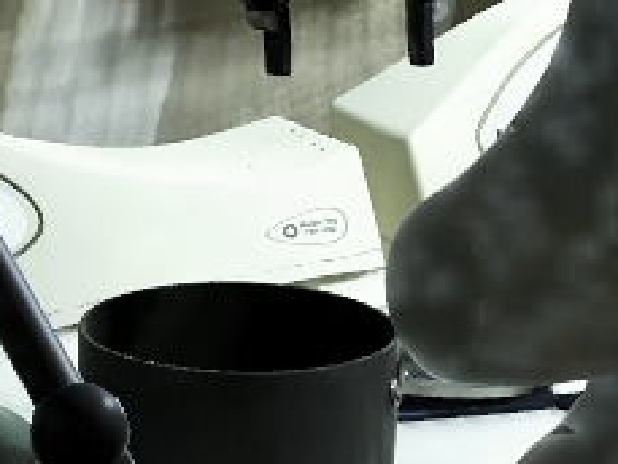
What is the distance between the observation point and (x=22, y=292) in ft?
8.712

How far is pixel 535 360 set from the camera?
10.006ft

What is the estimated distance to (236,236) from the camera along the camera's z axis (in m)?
3.973

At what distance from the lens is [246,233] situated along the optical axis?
3.978m

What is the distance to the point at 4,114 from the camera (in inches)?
168.22

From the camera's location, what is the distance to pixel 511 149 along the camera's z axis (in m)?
3.046

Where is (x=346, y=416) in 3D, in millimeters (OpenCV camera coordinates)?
(22, 106, 3456)

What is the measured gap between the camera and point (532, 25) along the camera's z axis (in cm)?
413.2

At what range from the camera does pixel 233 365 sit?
3.613 meters

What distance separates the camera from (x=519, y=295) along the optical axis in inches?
119.19
